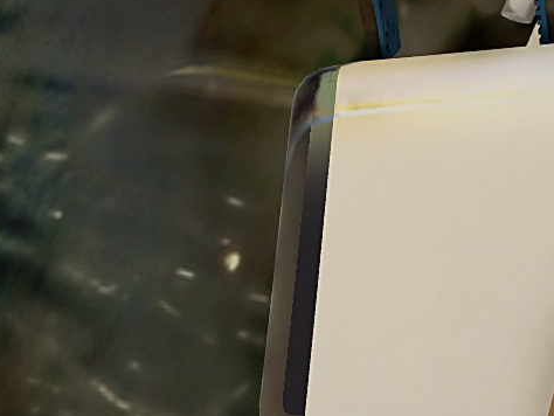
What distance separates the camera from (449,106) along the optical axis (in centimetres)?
44.8

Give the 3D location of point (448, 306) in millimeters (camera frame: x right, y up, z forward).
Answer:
(61, -35, 419)

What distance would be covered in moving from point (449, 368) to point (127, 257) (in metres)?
0.25

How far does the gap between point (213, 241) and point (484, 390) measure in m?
0.23

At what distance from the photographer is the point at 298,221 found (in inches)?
18.01

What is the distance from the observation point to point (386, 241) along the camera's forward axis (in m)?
0.44

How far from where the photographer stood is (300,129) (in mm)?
473

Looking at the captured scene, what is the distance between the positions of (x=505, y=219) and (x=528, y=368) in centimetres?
5.6

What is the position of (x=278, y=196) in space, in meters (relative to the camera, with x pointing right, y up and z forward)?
(0.001, 0.006, 0.594)

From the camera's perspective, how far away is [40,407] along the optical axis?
0.60 meters

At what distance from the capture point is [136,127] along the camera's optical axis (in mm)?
644

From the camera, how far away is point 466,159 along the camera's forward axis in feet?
1.44

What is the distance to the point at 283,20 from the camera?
0.63 meters

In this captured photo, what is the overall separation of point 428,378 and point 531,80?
0.12 m

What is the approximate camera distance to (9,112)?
68.3cm

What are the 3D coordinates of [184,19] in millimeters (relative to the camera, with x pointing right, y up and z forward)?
(-51, 105, 659)

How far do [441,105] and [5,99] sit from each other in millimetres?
322
